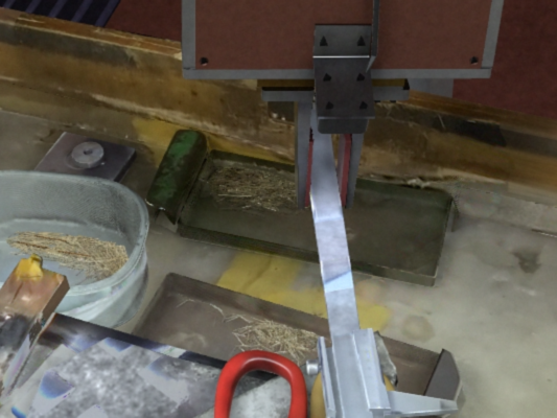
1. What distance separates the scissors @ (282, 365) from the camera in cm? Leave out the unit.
64
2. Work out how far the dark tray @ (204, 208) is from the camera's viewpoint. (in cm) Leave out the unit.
95
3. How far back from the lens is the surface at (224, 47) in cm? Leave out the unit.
59
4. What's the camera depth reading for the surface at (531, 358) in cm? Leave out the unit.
84
